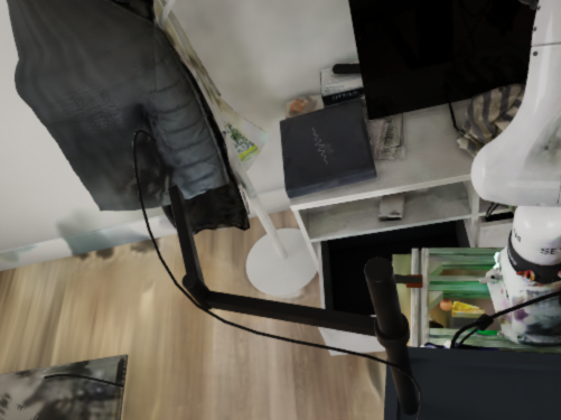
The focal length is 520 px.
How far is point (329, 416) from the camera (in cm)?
182.3
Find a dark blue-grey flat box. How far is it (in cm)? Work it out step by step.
Pixel: (318, 161)
Endpoints: (282, 158), (368, 138)
Size in pixels = sqrt((368 - 282)**2 + (158 - 138)**2) = 88 px
Physical size ~ 27.2 cm
Distance = focal length * physical size / size in pixels = 520 * 27.2 / 88 = 160.7 cm
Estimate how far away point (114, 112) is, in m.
1.344
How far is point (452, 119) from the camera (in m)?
1.570
